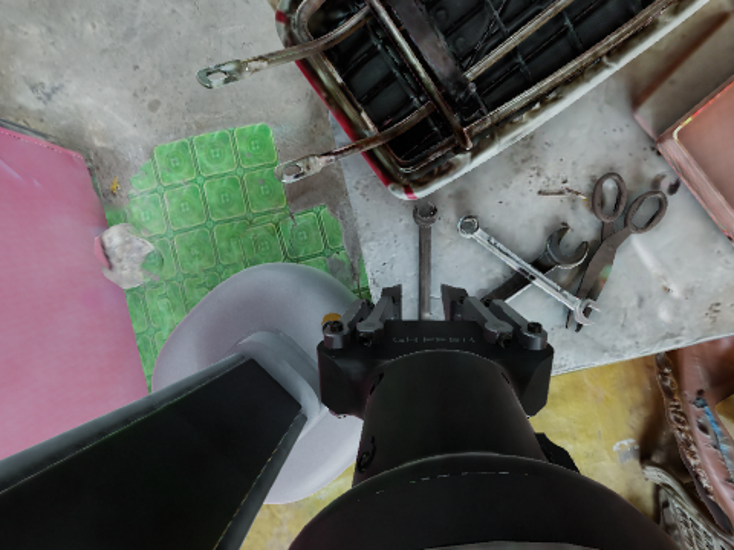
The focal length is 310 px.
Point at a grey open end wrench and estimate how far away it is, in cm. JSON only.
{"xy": [427, 220], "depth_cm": 26.2}
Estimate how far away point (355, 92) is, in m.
0.222
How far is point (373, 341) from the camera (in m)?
0.120
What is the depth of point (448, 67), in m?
0.200
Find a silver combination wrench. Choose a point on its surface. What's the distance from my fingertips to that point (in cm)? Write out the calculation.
Where the fingertips would meet: pixel (421, 285), depth ≈ 23.6 cm
Silver combination wrench: pixel (520, 268), depth ≈ 25.9 cm
Forward = object depth − fingertip depth = 25.9 − 23.6 = 2.3 cm
Right of the fingertips ≈ 8.5 cm
Down from the fingertips ≈ -1.4 cm
Distance = √(forward² + right² + down²) = √(2.3² + 8.5² + (-1.4)²) = 8.9 cm
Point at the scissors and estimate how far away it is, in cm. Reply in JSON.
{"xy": [604, 252], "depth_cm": 26.2}
